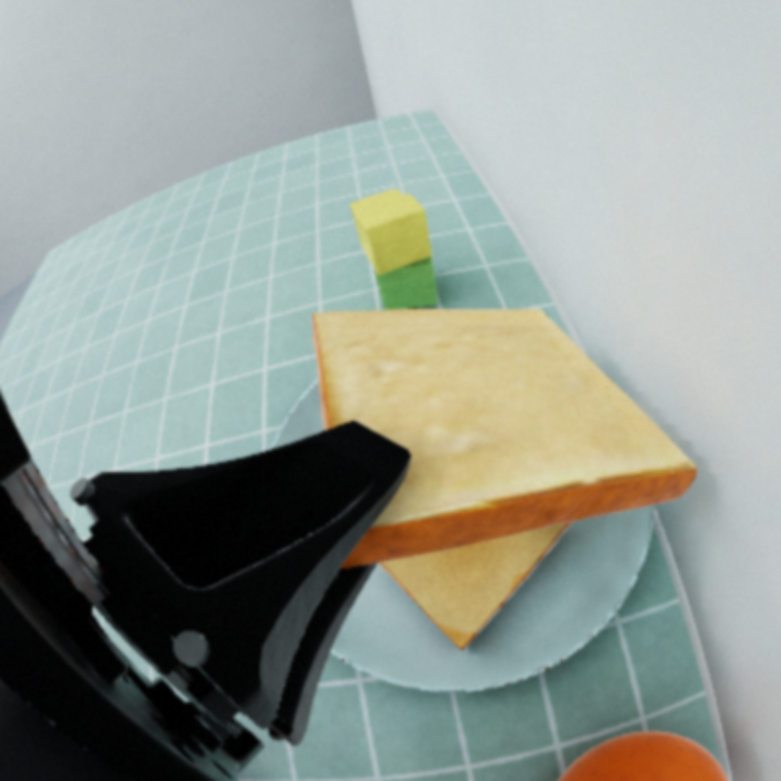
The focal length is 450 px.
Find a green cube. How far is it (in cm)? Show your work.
Position in the image: (420, 288)
Edges: (379, 293), (434, 280)
Size in pixels = √((434 − 379)² + (293 − 280)²) = 57 px
Real size ≈ 3.5 cm
Distance from the camera = focal length × real size ÷ size in pixels = 450 × 3.5 ÷ 57 = 27.6 cm
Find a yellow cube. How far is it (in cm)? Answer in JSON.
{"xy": [378, 223], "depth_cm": 22.1}
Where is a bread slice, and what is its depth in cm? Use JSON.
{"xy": [555, 457], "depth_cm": 12.7}
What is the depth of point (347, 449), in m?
0.109
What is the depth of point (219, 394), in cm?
26.8
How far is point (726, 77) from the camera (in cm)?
7.5
